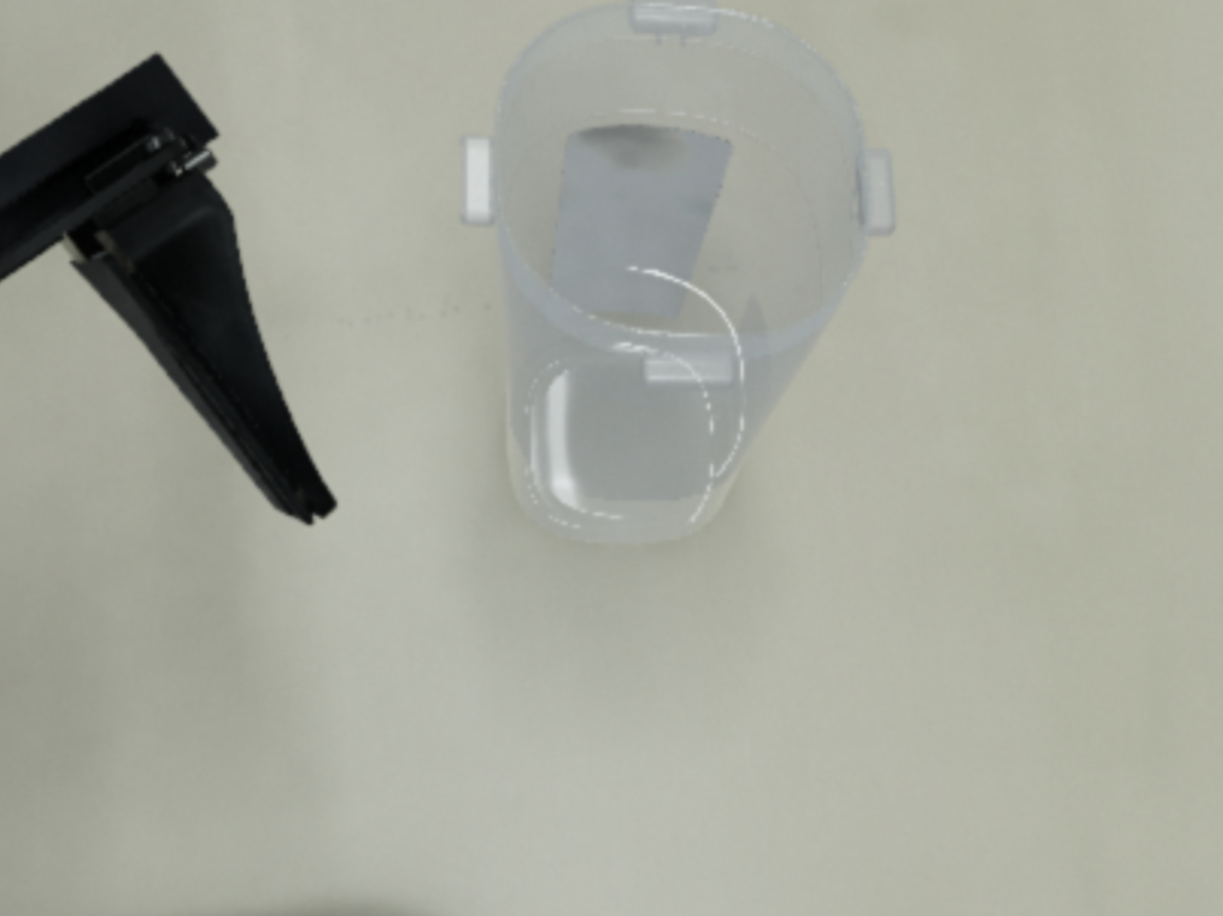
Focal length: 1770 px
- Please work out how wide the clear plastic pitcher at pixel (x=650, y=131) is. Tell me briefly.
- About 0.082 m, judging by the image.
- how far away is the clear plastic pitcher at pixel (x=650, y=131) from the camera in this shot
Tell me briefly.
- Looks like 0.418 m.
